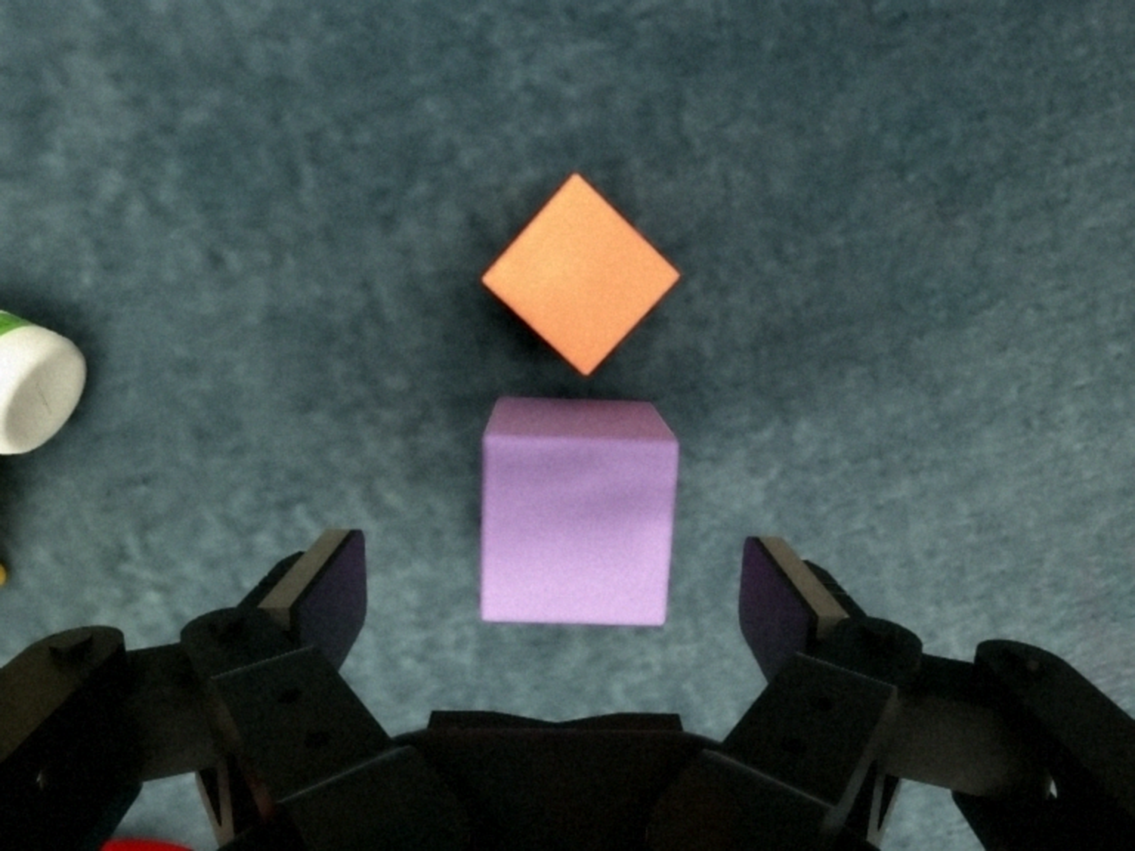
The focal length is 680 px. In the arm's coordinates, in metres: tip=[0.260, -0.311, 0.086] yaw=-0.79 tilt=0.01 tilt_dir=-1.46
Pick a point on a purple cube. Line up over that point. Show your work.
Purple cube: pixel (574, 529)
Going straight down, the gripper lands at: (553, 524)
Error right in the picture: about 0.006 m
Error up in the picture: about -0.001 m
Picture right, in the arm's axes = (cos(yaw), sin(yaw)) = (cos(-0.79), sin(-0.79)) = (0.704, -0.710)
Picture up, in the arm's axes = (-sin(yaw), cos(yaw)) = (0.710, 0.704)
Move = error right * picture right + error up * picture up = 0.006 * (0.704, -0.710) + (-0.001) * (0.710, 0.704) = (0.004, -0.005) m
Goal = tip + move = (0.260, -0.311) + (0.004, -0.005) = (0.264, -0.316) m
Distance to move = sqrt(0.004^2 + (-0.005)^2) = 0.006 m
Lined up before moving (within 0.02 m)? 0.006 < 0.02, so yes
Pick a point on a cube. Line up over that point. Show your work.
Cube: pixel (581, 248)
Going straight down, the gripper lands at: (553, 524)
Error right in the picture: about 0.006 m
Error up in the picture: about 0.069 m
Picture right, in the arm's axes = (cos(yaw), sin(yaw)) = (cos(-0.79), sin(-0.79)) = (0.704, -0.710)
Picture up, in the arm's axes = (-sin(yaw), cos(yaw)) = (0.710, 0.704)
Move = error right * picture right + error up * picture up = 0.006 * (0.704, -0.710) + 0.069 * (0.710, 0.704) = (0.053, 0.044) m
Goal = tip + move = (0.260, -0.311) + (0.053, 0.044) = (0.313, -0.267) m
Distance to move = sqrt(0.053^2 + 0.044^2) = 0.069 m
Lined up before moving (within 0.02 m)? 0.069 >= 0.02, so no
